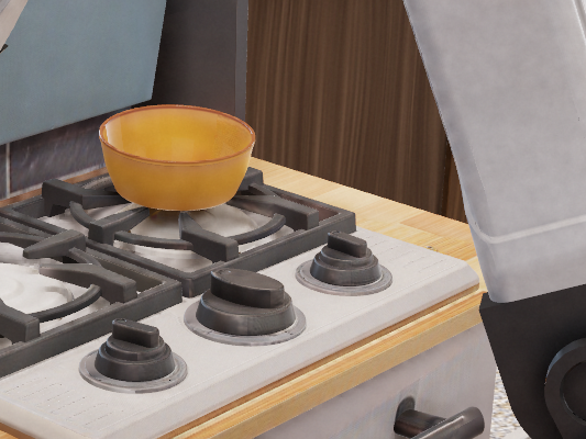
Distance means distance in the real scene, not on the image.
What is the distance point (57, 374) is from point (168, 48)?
32.7 centimetres

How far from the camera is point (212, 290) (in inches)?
39.44

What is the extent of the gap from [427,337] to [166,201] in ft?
0.50

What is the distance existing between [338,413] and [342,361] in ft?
0.13

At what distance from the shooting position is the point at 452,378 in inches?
42.90

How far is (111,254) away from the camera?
3.452 feet

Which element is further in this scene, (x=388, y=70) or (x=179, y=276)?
(x=388, y=70)

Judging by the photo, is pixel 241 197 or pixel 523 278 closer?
pixel 523 278

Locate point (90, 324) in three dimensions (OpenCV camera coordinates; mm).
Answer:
(-94, 49, 970)

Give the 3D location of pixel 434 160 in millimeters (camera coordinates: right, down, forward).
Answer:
(122, -51, 1808)

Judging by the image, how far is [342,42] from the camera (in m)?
1.65

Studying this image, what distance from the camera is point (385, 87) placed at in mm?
1717

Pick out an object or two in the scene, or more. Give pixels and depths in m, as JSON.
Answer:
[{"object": "stove knob", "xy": [122, 351], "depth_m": 0.929}, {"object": "orange bowl", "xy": [188, 172], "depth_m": 1.065}]

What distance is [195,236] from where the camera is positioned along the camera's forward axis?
1.05 meters

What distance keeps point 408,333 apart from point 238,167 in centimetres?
12.9

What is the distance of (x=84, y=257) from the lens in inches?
40.60

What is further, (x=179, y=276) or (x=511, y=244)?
(x=179, y=276)

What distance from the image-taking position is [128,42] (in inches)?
46.27
